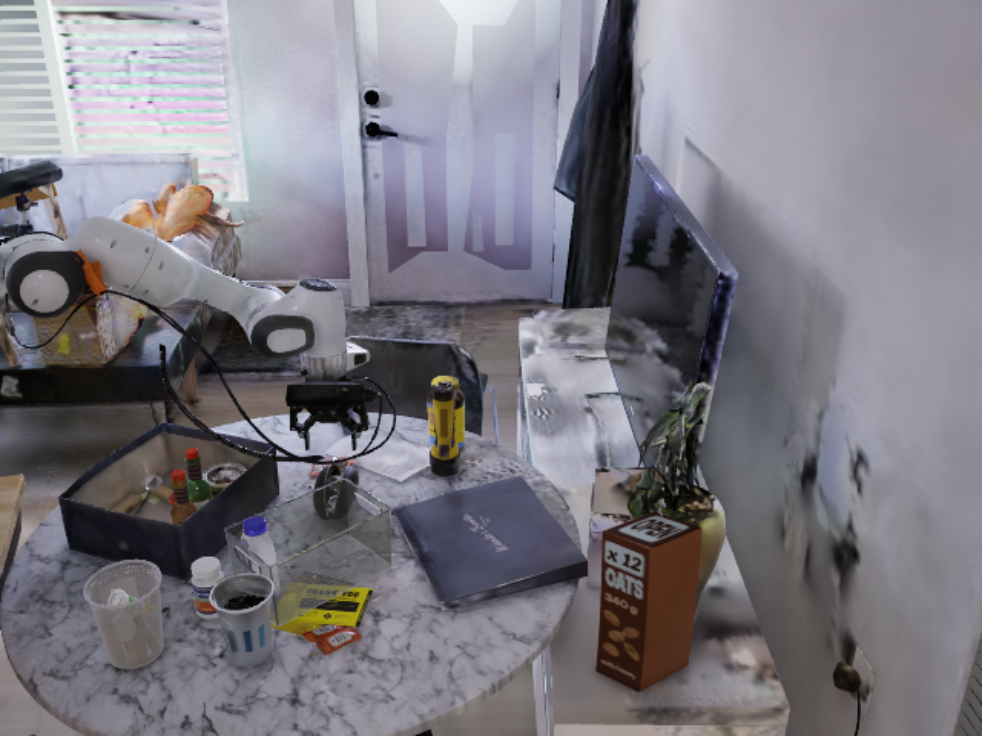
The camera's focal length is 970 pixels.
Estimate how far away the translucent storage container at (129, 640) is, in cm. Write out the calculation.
Real span ≈ 16.6 cm
Edge pixels: (120, 561), (125, 668)
Apparent span = √((125 − 120)² + (668 − 561)²) = 107 px
Distance from the camera = focal length × real span / apparent span = 970 × 16.6 / 107 = 150.5 cm
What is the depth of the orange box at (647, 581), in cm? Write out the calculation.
Real span ≈ 31.8 cm
Edge pixels: (639, 692), (653, 512)
Apparent span = √((653 − 639)² + (692 − 512)²) = 181 px
Distance from the camera = focal length × real span / apparent span = 970 × 31.8 / 181 = 170.4 cm
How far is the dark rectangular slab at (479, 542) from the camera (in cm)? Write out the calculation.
Real span ≈ 27.9 cm
Edge pixels: (415, 558), (559, 524)
Apparent span = √((559 − 415)² + (558 − 524)²) = 148 px
Distance from the camera = focal length × real span / apparent span = 970 × 27.9 / 148 = 182.9 cm
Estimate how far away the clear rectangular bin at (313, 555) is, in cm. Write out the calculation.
Real span ≈ 19.3 cm
Edge pixels: (291, 499), (339, 594)
Apparent span = √((339 − 291)² + (594 − 499)²) = 106 px
Distance from the camera = focal length × real span / apparent span = 970 × 19.3 / 106 = 176.6 cm
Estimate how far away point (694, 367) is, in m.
1.922
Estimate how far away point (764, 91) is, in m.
2.190
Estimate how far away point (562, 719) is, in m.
1.670
